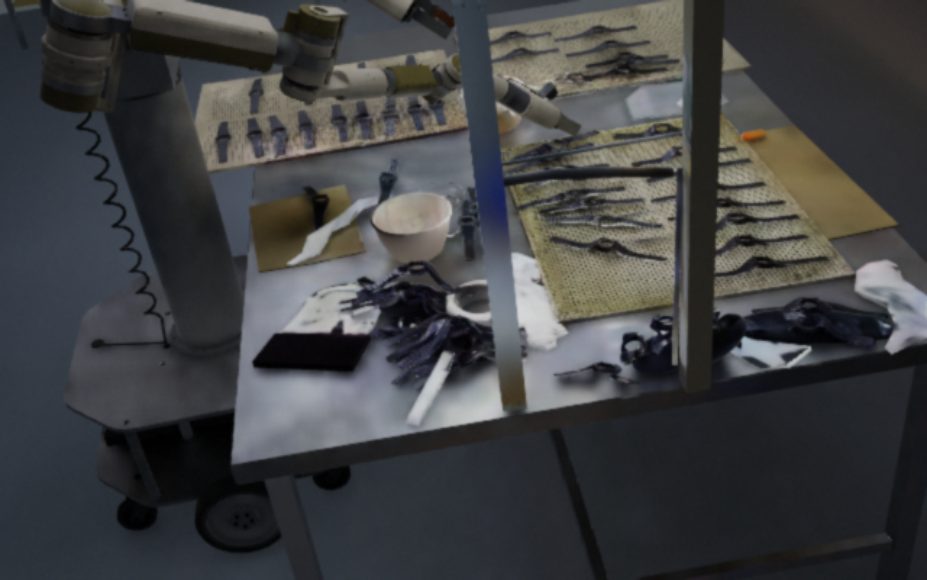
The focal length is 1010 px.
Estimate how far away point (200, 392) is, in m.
2.048
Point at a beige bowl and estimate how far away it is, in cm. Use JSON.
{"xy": [393, 222], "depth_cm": 186.6}
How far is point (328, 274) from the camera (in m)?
1.811
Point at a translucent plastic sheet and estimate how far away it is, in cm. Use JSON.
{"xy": [656, 102], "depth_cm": 223.5}
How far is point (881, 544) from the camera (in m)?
1.784
